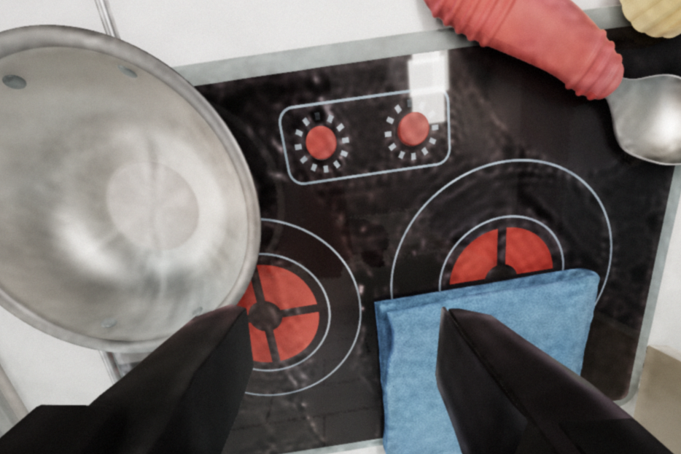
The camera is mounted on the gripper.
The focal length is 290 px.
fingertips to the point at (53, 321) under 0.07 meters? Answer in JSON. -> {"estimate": false}
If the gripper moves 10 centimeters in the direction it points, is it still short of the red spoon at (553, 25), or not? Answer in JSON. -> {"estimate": false}
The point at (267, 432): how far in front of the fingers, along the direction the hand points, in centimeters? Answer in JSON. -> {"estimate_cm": 4.4}
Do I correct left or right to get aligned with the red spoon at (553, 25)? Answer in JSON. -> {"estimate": "right"}
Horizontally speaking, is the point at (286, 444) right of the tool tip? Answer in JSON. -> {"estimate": false}
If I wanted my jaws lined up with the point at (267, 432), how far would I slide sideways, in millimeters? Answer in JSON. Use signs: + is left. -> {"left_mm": 41}
